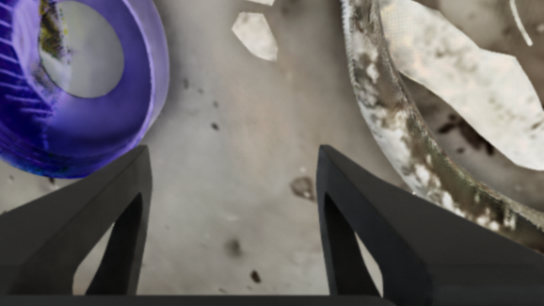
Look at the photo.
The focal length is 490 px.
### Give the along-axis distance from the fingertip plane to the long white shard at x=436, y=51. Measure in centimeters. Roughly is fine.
7 cm

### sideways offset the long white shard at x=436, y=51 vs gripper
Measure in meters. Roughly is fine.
right 0.08 m

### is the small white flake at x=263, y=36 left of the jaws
nope

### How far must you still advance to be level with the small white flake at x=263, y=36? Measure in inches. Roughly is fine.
3 in

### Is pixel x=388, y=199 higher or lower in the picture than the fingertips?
lower

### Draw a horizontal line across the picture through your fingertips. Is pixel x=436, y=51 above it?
yep

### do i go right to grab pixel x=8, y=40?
nope

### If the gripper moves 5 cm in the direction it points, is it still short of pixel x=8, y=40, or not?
yep

